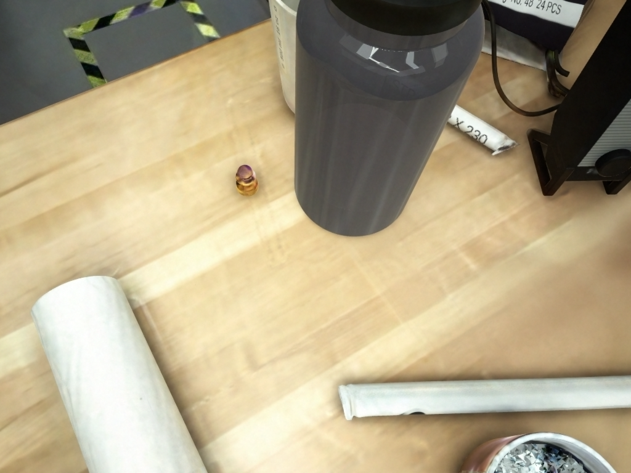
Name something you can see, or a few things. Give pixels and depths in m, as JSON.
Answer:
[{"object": "thick white roll", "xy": [137, 415], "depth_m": 0.259}, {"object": "small shiny figurine", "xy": [244, 188], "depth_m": 0.365}, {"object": "thin white tube", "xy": [415, 399], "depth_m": 0.300}, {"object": "black cable", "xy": [492, 34], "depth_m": 0.390}]

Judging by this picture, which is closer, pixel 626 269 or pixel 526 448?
pixel 526 448

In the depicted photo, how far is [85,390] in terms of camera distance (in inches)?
10.29

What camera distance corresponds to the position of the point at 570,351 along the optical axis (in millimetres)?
331

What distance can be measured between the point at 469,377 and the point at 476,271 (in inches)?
3.05

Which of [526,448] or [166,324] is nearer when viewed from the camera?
[526,448]

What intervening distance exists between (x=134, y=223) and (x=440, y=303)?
236 mm

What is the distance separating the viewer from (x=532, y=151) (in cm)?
39.6

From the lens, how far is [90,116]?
39.9 cm

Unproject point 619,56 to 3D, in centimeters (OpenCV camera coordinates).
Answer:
(18.6, -11.0, 29.0)

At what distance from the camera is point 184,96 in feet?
1.349

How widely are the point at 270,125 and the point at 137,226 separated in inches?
5.36

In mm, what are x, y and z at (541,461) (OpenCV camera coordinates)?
(126, 126, 265)

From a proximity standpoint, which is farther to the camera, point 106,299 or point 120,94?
point 120,94

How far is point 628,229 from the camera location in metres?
0.373

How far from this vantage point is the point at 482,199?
379 millimetres

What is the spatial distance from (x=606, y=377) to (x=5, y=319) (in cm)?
40.7

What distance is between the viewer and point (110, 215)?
0.362 meters
